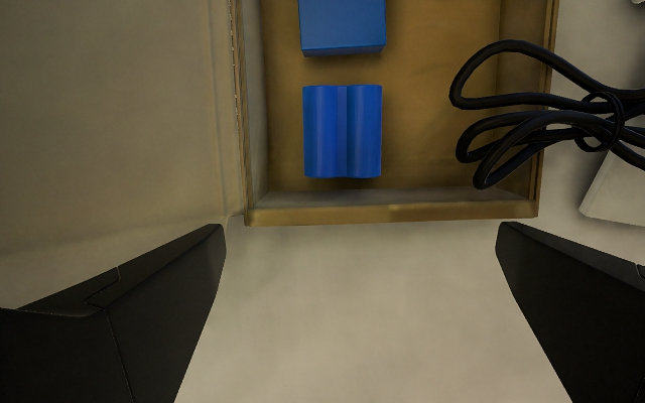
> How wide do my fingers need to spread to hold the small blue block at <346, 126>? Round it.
3 cm
